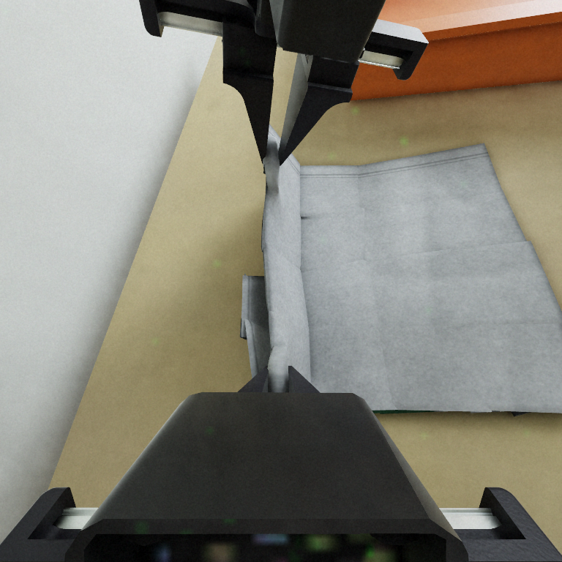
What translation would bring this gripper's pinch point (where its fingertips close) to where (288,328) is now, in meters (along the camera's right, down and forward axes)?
(0.008, -0.022, 0.037)

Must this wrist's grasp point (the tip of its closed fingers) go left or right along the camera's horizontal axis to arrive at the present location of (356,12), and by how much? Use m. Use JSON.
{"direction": "right", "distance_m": 0.029}

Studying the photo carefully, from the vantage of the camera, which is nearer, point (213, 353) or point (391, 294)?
point (391, 294)

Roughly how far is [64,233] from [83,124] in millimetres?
169

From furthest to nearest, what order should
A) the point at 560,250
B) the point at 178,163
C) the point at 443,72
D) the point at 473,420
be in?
the point at 178,163 > the point at 443,72 > the point at 560,250 > the point at 473,420

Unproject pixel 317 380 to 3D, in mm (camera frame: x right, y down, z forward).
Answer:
(34, 92, 239)

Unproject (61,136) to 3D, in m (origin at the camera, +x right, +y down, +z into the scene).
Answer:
(-0.312, -0.205, 0.367)

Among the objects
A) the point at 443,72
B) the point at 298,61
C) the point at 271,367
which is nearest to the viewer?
the point at 271,367

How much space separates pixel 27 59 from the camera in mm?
322

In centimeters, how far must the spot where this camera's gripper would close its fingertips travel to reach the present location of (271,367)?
1.5

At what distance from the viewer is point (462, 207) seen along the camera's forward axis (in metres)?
0.269

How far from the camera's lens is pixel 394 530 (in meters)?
0.023

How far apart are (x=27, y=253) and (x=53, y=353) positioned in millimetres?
151

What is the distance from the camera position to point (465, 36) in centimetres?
27.3

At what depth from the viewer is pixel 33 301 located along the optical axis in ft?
1.166

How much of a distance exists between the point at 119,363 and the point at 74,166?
12.01 inches

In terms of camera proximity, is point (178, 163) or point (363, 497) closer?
point (363, 497)

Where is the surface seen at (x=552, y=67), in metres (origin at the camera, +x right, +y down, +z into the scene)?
(0.300, -0.236, 0.286)

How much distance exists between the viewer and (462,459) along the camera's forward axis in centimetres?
20.9

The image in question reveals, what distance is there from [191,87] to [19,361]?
64.5 cm

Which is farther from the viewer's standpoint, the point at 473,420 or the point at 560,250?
the point at 560,250

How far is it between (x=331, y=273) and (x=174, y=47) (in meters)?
0.631

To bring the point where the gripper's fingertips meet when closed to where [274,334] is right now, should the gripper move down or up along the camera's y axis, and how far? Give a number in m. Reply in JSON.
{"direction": "up", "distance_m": 0.021}

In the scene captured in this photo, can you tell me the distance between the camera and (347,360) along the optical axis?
0.790ft

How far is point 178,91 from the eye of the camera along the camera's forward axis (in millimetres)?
576

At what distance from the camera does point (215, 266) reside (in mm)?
321

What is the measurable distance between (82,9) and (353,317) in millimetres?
574
